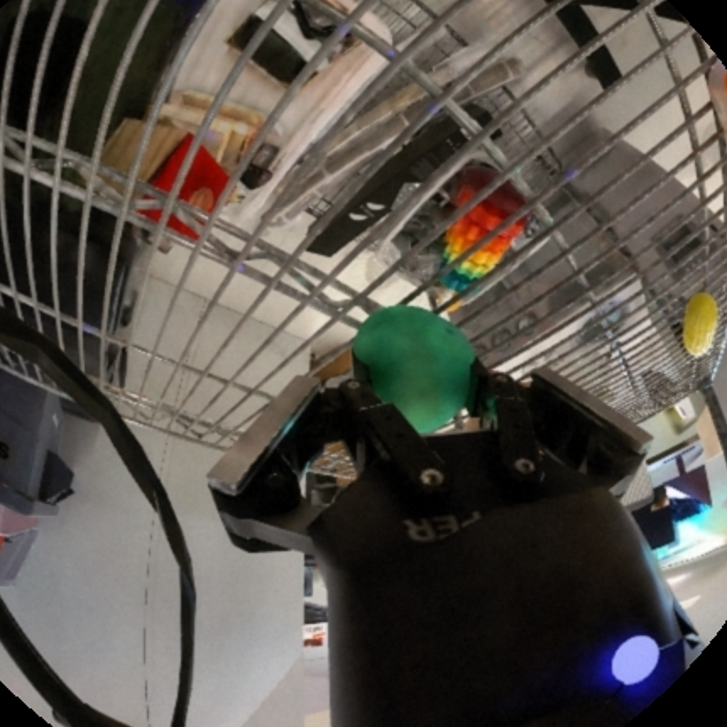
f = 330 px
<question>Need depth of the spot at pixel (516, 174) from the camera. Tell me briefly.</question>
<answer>About 10.8 centimetres.</answer>
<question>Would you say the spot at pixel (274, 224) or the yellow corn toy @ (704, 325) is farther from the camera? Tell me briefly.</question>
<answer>Looks like the spot at pixel (274, 224).</answer>
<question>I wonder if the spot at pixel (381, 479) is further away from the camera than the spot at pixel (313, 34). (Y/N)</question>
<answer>N.</answer>
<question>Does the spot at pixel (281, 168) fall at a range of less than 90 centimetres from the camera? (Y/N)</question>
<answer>Y.</answer>
